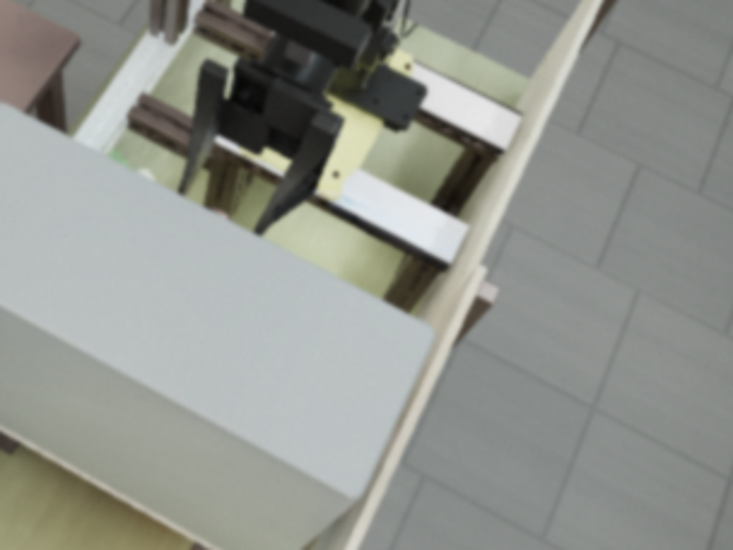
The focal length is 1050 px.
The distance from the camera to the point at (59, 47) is 149 cm.
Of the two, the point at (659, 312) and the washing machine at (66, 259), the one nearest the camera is the washing machine at (66, 259).
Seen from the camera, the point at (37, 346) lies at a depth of 76 cm.
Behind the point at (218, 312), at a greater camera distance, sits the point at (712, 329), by 167 cm.
